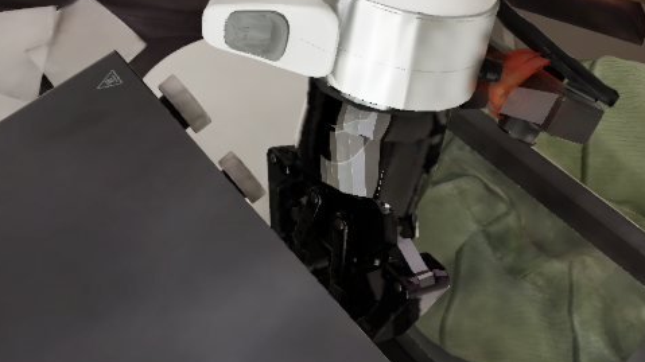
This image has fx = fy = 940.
Input: Find the depth of point [486, 104].
(A) 46.5 centimeters
(B) 98.2 centimeters
(C) 22.0 centimeters
(D) 10.4 centimeters
Output: (A)
Input: depth of point [62, 304]
(A) 29.2 centimeters
(B) 48.1 centimeters
Output: (B)
Input: Find the depth of point [6, 51].
(A) 158.0 centimeters
(B) 340.8 centimeters
Output: (A)
Input: closer to camera: point [265, 97] or point [158, 345]?
(A) point [265, 97]
(B) point [158, 345]
Output: (B)
Input: Please give distance of point [486, 104] from point [167, 240].
(A) 17.7 centimeters
(B) 9.6 centimeters
Output: (A)
